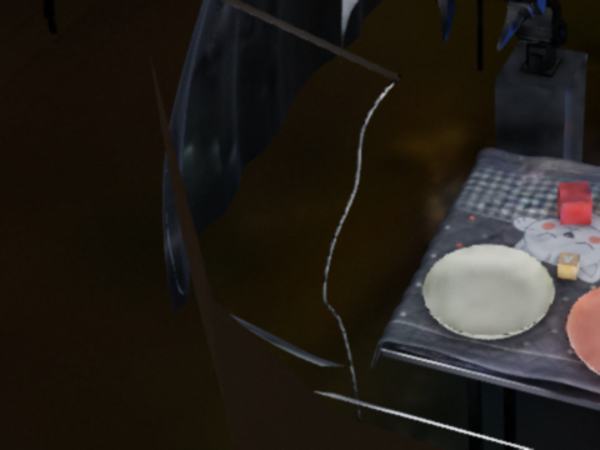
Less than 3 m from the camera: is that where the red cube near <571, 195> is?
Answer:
yes
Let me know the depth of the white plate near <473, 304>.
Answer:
1.67 m
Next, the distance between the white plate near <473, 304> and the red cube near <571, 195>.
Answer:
0.26 m
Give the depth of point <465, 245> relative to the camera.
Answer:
1.77 m
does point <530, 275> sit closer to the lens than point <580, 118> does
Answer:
yes
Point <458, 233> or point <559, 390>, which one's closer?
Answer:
point <559, 390>
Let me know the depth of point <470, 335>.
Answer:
1.60 m
